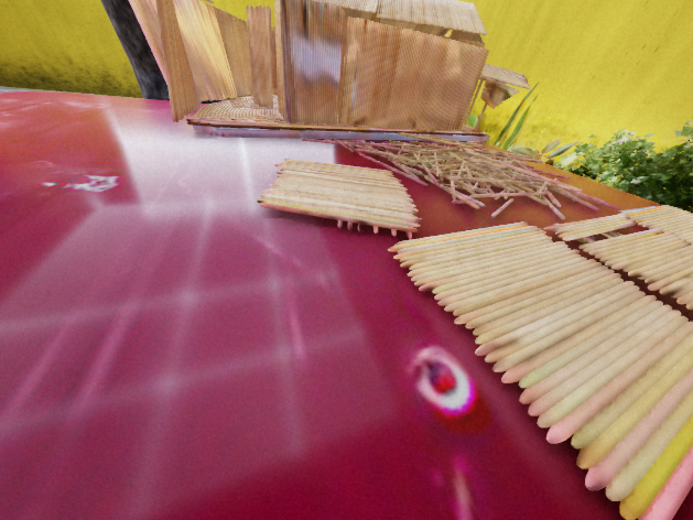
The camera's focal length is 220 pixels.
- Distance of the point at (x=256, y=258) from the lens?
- approx. 62 millimeters
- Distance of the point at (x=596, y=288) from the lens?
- approx. 65 millimeters
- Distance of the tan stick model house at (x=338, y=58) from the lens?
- approx. 156 millimeters
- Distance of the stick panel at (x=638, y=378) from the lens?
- approx. 44 millimeters
